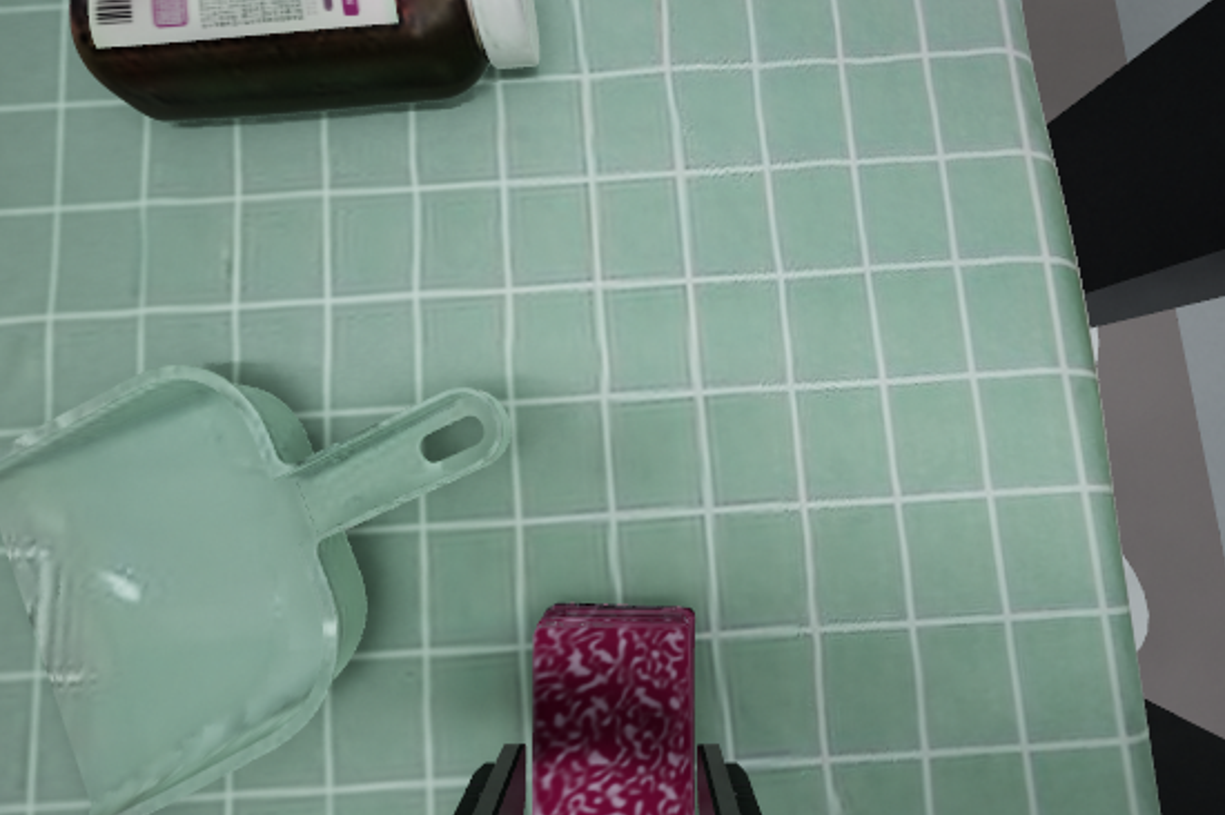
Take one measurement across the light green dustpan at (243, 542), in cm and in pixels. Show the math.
Actual size ~ 13.0 cm
Edges: (153, 369), (325, 698)
Size in pixels = sqrt((325 - 153)**2 + (698 - 369)**2) = 371 px
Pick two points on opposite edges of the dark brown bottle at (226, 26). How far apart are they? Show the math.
Actual size ~ 14.2 cm
Edges: (73, 40), (471, 4)
Size in pixels = sqrt((471 - 73)**2 + (40 - 4)**2) = 400 px
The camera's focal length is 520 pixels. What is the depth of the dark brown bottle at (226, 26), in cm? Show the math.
Depth = focal length * actual size / size in pixels = 520 * 14.2 / 400 = 18.5 cm
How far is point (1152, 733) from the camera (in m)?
0.440
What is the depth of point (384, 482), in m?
0.185
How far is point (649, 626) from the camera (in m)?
0.189
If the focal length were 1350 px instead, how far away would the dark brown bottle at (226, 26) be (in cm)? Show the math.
Depth = focal length * actual size / size in pixels = 1350 * 14.2 / 400 = 47.9 cm
